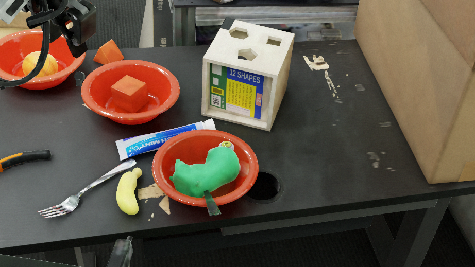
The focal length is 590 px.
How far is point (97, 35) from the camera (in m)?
2.503
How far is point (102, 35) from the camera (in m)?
2.509
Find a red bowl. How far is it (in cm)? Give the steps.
Pixel: (163, 86)
Edges: (81, 92), (179, 92)
Apparent size = 179 - 81 = 98 px
Physical size ≈ 17.6 cm
Distance from the camera = focal length * physical size / apparent size = 590 * 17.6 / 98 = 106.0 cm
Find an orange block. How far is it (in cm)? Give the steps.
Pixel: (128, 91)
Edges: (111, 85), (147, 101)
Apparent size = sqrt((147 - 111)^2 + (101 - 85)^2) = 39 px
Physical size ≈ 7.5 cm
Distance from the camera = focal length * physical size / apparent size = 590 * 7.5 / 39 = 113.5 cm
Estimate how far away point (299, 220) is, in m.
1.047
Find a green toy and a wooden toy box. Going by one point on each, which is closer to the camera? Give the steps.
Green toy: at (218, 175), depth ≈ 96.4 cm
Wooden toy box: at (264, 88), depth ≈ 110.3 cm
Depths: 96.4 < 110.3
Closer: green toy
